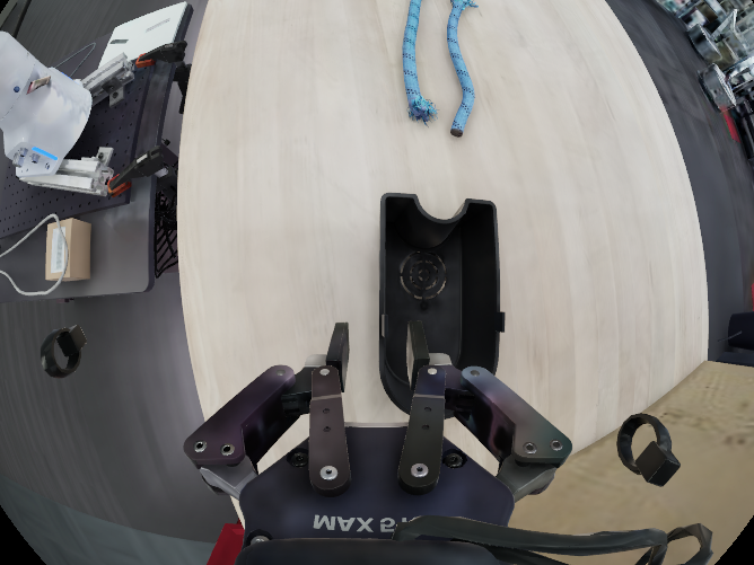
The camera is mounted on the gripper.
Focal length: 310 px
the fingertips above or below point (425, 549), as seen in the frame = above
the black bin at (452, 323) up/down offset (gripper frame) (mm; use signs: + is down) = 50
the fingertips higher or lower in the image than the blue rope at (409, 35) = lower
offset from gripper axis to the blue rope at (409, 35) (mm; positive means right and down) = 35, -248
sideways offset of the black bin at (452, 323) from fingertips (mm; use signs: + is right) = 68
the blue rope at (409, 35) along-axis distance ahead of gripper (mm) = 218
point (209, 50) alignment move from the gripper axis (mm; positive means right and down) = -206, -248
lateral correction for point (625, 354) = right
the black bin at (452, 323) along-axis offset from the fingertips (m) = 0.096
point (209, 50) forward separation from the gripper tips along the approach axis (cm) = 19.7
